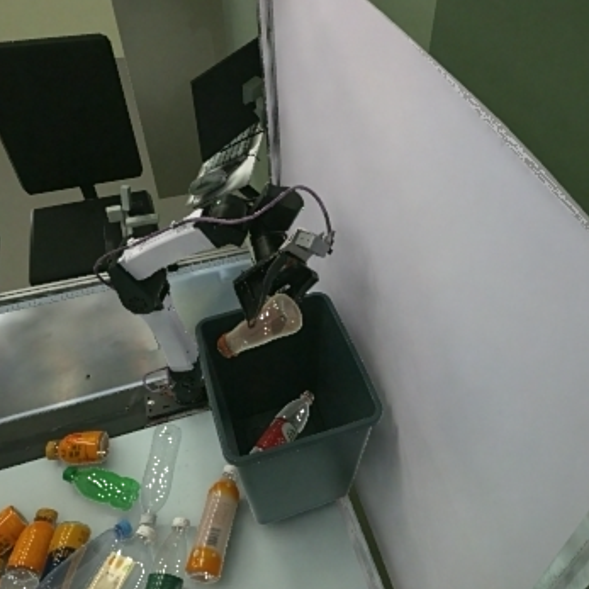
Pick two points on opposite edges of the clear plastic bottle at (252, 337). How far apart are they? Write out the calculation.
Real size ≈ 15.2 cm
Edges: (227, 357), (297, 304)
Apparent size = √((297 - 227)² + (357 - 304)²) = 88 px
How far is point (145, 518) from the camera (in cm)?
107.2
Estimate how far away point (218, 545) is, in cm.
103.1
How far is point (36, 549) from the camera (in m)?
1.008
